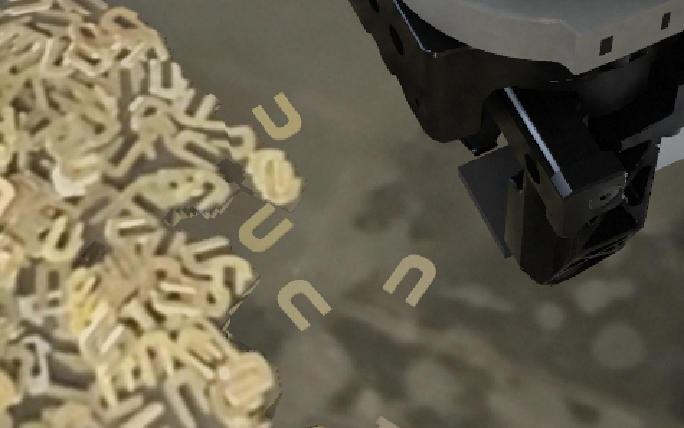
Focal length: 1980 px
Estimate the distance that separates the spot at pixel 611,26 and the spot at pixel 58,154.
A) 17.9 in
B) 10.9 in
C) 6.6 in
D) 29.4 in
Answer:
C)
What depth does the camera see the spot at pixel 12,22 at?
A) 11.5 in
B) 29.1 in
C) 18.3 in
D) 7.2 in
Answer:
C)
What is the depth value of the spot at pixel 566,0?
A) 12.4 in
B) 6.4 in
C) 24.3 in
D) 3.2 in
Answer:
A)
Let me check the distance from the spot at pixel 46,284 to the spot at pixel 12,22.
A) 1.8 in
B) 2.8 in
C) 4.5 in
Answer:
B)
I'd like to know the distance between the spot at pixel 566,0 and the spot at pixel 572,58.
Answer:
0.4 in
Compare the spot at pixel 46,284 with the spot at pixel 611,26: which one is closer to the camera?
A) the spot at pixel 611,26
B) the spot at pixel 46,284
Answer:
A)
